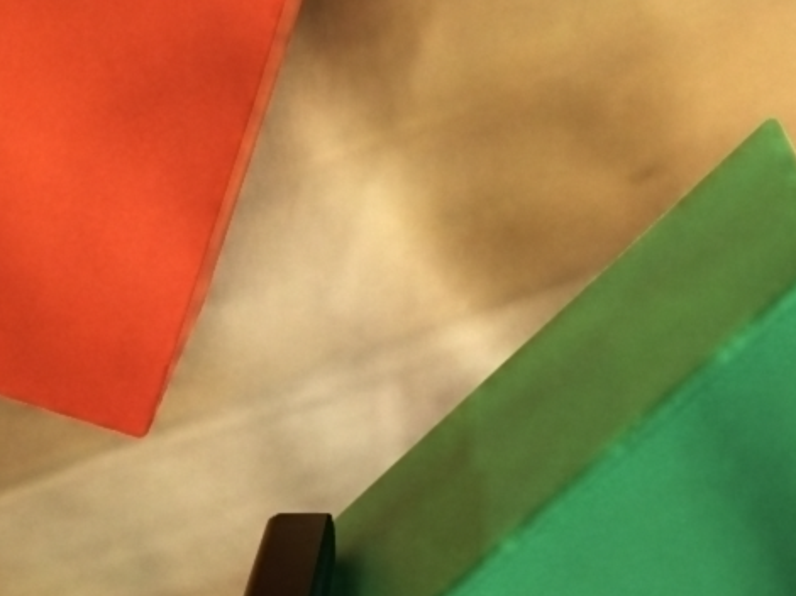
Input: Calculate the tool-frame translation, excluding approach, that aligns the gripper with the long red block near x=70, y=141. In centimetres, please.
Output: 5.1 left; 4.9 up
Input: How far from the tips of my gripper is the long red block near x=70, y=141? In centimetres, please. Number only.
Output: 7.1
